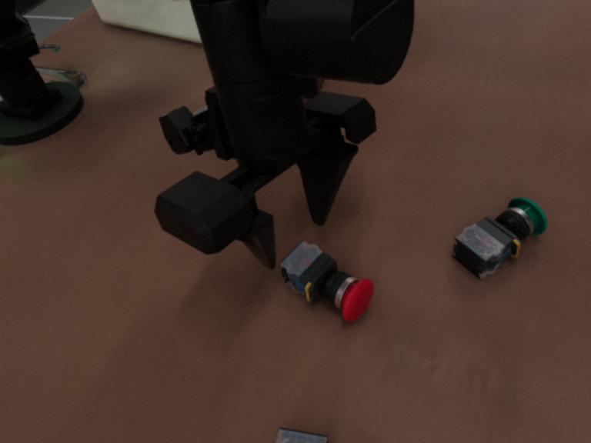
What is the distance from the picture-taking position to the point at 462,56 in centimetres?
64.1

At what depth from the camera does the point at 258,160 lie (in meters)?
0.31

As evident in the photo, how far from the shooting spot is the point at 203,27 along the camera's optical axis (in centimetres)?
26.4

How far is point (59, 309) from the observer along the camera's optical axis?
429mm

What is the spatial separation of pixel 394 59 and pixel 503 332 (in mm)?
242

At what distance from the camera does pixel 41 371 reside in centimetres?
38.7

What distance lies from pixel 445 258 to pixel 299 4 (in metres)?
0.28

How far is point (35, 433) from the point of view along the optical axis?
351 mm

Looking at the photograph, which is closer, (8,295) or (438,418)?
(438,418)

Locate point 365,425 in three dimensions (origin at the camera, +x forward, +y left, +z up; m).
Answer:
(0.325, -0.050, -0.148)

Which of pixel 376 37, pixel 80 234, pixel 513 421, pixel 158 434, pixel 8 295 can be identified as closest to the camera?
pixel 376 37

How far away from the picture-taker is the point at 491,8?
72.6 centimetres

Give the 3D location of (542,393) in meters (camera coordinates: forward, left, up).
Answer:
(0.324, -0.179, -0.124)

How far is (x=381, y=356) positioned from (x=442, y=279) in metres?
0.09

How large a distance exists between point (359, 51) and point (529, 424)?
27.7cm

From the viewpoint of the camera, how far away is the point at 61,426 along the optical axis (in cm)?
35.2

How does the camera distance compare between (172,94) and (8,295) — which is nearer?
(8,295)
